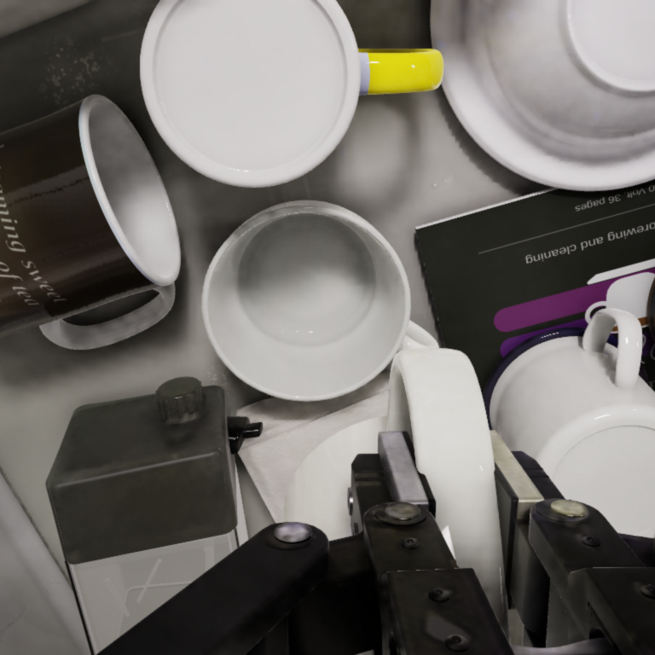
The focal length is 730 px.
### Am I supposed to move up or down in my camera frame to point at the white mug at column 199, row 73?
up

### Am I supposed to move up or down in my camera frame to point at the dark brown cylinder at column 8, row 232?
up

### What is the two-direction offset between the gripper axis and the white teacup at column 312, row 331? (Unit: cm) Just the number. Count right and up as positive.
[-2.4, -2.3]

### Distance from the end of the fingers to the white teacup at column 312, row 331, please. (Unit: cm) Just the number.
23.3

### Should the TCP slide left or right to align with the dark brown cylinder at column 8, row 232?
left

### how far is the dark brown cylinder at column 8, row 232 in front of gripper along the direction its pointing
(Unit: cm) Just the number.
14.3

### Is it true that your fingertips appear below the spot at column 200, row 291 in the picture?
Yes

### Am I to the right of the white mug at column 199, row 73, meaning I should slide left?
Yes

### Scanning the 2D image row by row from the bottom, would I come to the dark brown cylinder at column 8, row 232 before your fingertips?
No

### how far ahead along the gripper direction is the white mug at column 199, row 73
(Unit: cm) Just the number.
12.5

